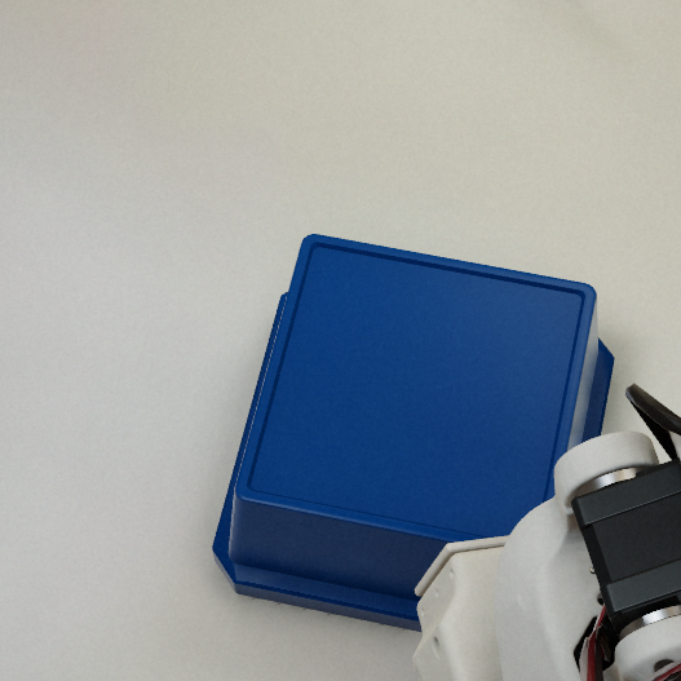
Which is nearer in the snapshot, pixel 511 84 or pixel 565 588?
pixel 565 588

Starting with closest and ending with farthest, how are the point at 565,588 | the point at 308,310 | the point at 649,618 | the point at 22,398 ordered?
1. the point at 649,618
2. the point at 565,588
3. the point at 308,310
4. the point at 22,398

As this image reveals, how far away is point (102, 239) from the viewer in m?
0.71

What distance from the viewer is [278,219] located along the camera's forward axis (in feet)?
2.35

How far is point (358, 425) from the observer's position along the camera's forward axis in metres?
0.62

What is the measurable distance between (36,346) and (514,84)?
0.20 metres

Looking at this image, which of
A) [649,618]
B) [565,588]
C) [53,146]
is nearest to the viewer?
[649,618]

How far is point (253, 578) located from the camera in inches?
25.19

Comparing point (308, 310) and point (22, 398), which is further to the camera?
point (22, 398)

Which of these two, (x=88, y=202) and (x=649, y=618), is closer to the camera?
(x=649, y=618)

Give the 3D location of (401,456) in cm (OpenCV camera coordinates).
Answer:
(1.8, 3.5, 61.2)

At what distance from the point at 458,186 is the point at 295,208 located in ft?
0.19

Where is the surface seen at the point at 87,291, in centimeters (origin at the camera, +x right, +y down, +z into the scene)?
(-8.7, -1.7, 70.4)

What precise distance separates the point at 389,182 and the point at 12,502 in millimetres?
174

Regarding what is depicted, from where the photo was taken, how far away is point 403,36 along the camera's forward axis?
753mm

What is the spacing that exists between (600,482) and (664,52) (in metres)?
0.32

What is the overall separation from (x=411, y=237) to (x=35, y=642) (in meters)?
0.19

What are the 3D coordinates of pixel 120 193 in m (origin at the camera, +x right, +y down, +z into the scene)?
(-0.078, -0.052, 0.723)

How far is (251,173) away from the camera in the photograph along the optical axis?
0.73 metres

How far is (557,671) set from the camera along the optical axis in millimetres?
479

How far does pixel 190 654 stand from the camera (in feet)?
2.10

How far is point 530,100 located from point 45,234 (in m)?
0.18

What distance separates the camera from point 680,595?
1.475 feet
